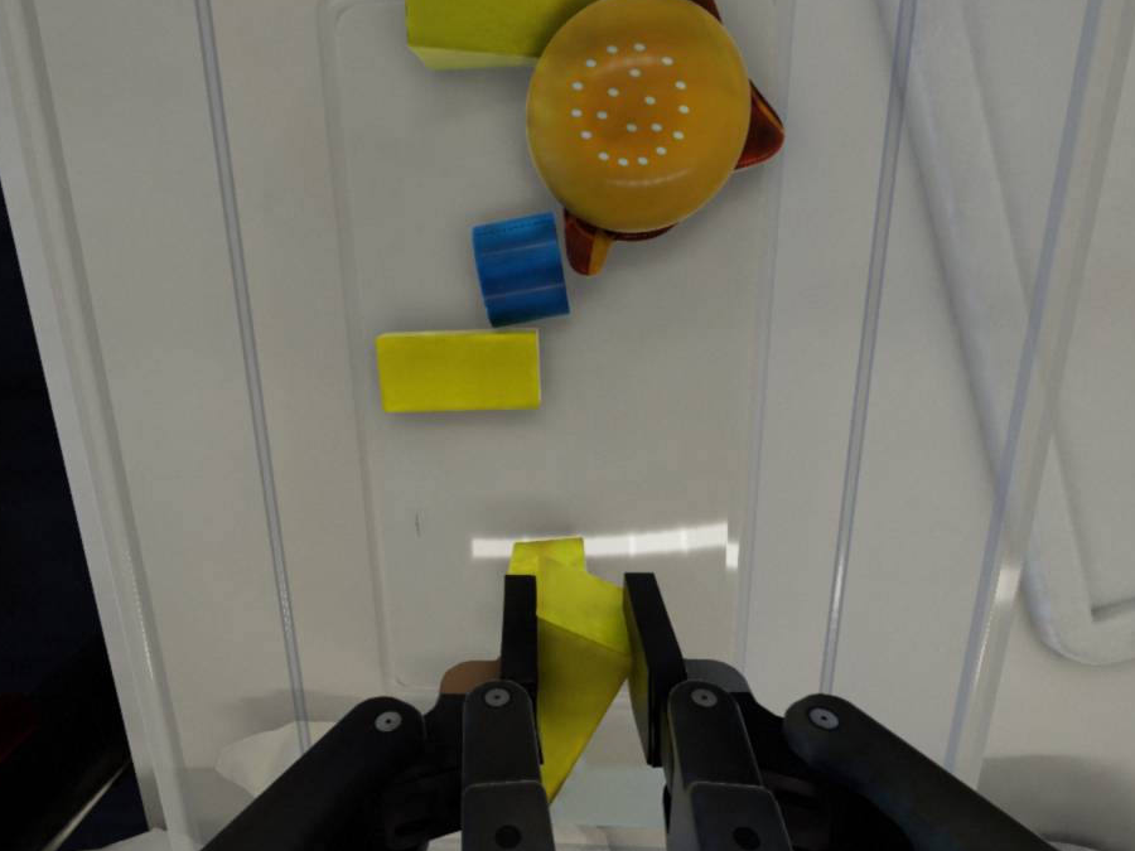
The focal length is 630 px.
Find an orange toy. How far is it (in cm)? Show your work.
Position in the image: (627, 136)
Edges: (525, 110), (750, 110)
Size in pixels = 750 - 525 = 225 px
Physical size ≈ 7.0 cm
Depth = focal length · physical size / size in pixels = 630 · 7.0 / 225 = 19.6 cm
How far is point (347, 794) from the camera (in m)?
0.093
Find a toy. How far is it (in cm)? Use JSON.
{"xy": [597, 245], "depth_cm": 21.8}
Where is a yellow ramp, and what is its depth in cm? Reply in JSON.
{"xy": [479, 28], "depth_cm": 19.8}
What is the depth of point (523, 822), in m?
0.083
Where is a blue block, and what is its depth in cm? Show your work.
Position in the image: (510, 291)
Edges: (511, 219), (529, 321)
Size in pixels = √((529 - 511)² + (321 - 219)²) = 104 px
Physical size ≈ 3.6 cm
Depth = focal length · physical size / size in pixels = 630 · 3.6 / 104 = 21.8 cm
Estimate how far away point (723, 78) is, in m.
0.189
